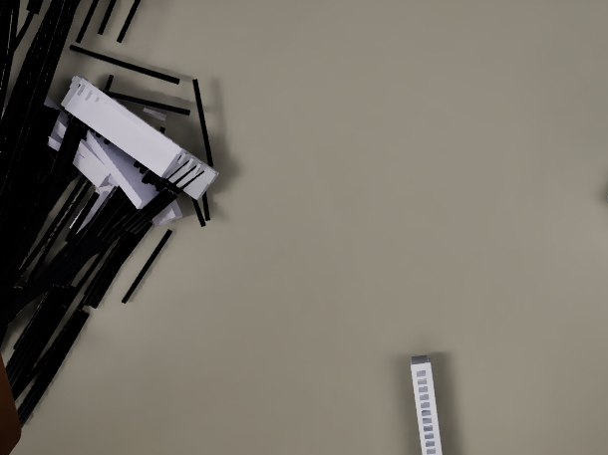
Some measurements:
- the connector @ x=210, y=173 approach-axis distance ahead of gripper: 12 centimeters
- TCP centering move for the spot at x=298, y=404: left 3 centimeters / down 8 centimeters
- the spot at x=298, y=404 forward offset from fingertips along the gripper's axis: 11 centimeters
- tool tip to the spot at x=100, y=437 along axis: 11 centimeters
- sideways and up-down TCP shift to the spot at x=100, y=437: left 8 centimeters / down 9 centimeters
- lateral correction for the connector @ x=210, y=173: left
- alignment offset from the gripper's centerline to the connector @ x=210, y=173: left 5 centimeters / down 2 centimeters
